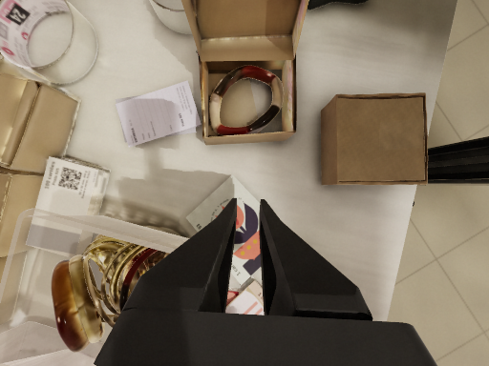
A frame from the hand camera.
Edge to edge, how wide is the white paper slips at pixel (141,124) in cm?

4.7 centimeters

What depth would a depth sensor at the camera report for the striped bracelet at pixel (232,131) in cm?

16.4 centimeters

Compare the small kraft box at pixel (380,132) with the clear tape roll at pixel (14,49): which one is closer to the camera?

the small kraft box

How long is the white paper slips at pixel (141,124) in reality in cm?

7.9 centimeters

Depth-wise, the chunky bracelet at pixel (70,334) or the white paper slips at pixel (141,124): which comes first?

the chunky bracelet

